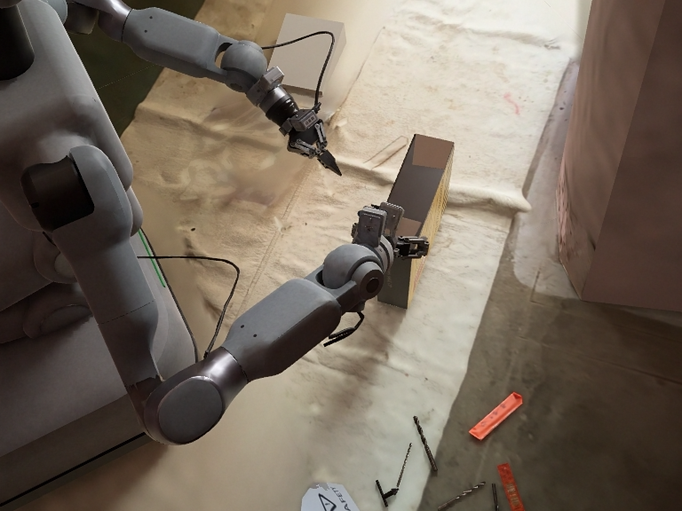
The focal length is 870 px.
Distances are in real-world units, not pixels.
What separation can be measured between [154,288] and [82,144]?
1.706ft

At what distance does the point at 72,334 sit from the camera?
5.371 ft

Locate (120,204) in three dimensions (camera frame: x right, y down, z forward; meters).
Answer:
(-0.304, -0.070, 1.197)

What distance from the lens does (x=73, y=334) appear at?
1.638 m

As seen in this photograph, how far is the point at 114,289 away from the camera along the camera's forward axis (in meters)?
1.197

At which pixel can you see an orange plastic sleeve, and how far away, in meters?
(515,397), 1.753 meters

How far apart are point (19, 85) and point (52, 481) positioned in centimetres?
81.2

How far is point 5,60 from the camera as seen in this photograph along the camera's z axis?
1.225 metres

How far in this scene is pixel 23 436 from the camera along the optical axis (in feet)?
5.113

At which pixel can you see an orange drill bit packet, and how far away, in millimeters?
(508,475), 1675 millimeters

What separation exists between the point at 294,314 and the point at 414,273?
536mm

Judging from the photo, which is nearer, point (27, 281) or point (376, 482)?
point (27, 281)

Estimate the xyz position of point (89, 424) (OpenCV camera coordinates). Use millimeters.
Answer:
(-461, 310, 1591)

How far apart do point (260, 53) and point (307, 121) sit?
0.184 meters

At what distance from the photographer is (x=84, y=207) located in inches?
46.86

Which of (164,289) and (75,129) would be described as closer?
(75,129)

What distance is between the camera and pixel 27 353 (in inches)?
64.02

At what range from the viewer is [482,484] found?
65.69 inches

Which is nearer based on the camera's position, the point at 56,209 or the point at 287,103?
the point at 56,209
